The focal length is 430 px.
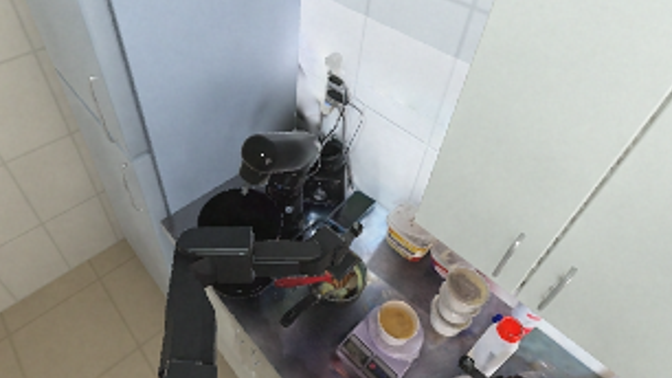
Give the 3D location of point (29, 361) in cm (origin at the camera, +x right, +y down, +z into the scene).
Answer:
(-141.5, 77.4, 185.5)

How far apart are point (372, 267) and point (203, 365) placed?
748mm

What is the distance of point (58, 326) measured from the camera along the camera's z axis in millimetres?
1965

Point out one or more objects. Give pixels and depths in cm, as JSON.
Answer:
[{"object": "black stand mixer", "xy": [295, 152], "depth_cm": 110.1}, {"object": "lilac digital kitchen scale", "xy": [376, 352], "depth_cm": 119.5}]

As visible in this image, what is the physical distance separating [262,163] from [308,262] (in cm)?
25.8

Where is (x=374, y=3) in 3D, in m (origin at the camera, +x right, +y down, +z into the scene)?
(0.087, -0.489, 1.077)

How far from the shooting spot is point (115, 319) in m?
2.026

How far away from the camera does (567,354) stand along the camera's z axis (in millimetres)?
1292

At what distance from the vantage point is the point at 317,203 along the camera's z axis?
149.0 centimetres

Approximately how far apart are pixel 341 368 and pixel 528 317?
0.499 metres

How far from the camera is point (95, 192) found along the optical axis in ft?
6.403

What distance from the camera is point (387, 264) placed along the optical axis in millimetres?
1391

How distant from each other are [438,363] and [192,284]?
70.4 centimetres

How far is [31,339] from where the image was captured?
1911 millimetres

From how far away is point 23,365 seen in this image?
184.0 cm
